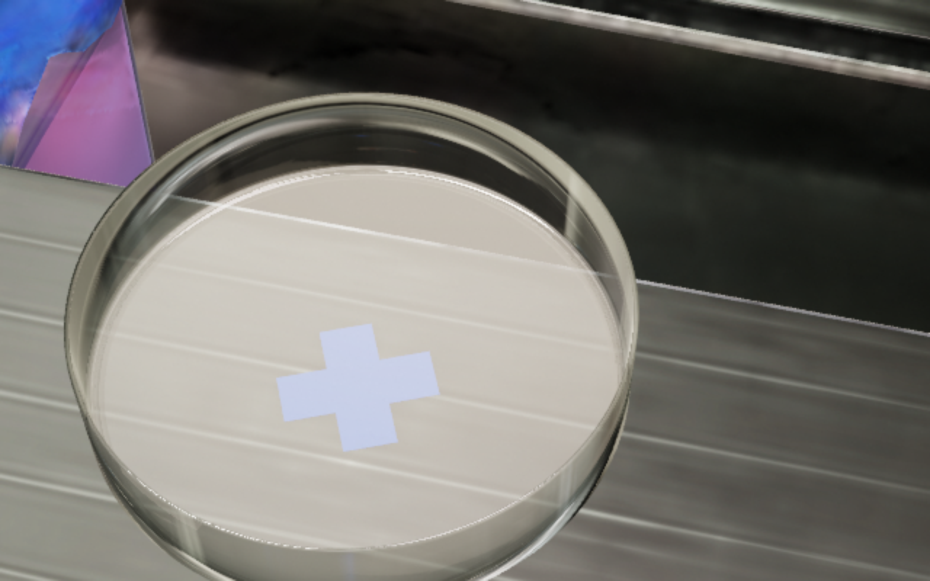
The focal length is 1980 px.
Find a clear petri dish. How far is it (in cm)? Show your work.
Position in the image: (339, 358)
Endpoints: (63, 336), (637, 336)
Size in the image = 637 - 63 = 574 px
Physical size ≈ 9.3 cm
Distance from the camera = focal length × physical size / size in the image = 1980 × 9.3 / 574 = 32.1 cm
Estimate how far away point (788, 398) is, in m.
0.32
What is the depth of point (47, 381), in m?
0.33
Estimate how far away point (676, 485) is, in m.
0.31
